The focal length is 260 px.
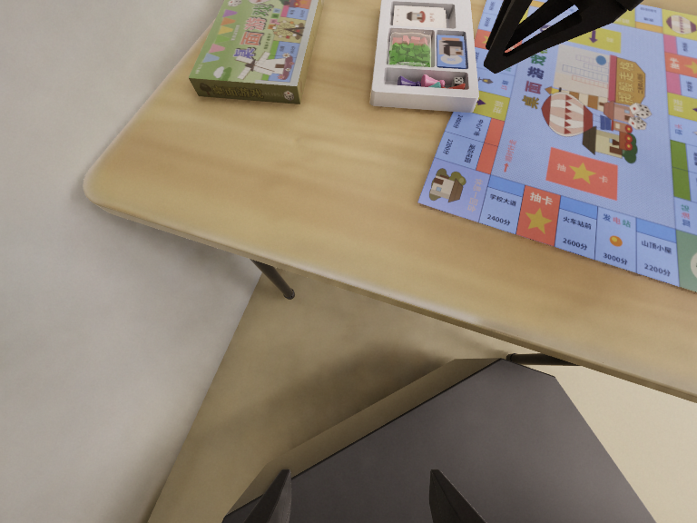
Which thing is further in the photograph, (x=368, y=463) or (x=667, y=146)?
(x=368, y=463)

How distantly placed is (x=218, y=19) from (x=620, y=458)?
1.12m

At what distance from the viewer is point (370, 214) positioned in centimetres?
24.7

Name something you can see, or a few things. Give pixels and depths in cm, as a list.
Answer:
- blue card pack [450,54]: 29.9 cm
- white cards [403,16]: 32.8 cm
- green game box [278,53]: 29.3 cm
- white game tray [384,94]: 28.2 cm

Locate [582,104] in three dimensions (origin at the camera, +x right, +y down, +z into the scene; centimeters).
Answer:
(26.0, -17.4, 29.4)

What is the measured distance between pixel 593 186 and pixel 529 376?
1.060 feet

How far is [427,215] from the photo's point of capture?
0.25 metres

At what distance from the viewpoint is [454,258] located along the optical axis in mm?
232

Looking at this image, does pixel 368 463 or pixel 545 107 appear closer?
pixel 545 107

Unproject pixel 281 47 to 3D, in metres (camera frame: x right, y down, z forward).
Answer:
(-0.075, -0.239, 0.296)

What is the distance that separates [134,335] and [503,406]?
57.5 cm

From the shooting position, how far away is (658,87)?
0.30m

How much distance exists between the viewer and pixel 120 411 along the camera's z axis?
0.41m

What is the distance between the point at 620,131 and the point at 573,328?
0.23 m

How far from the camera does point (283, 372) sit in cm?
67.1

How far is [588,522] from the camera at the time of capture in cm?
36.9

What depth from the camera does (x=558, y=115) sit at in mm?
287
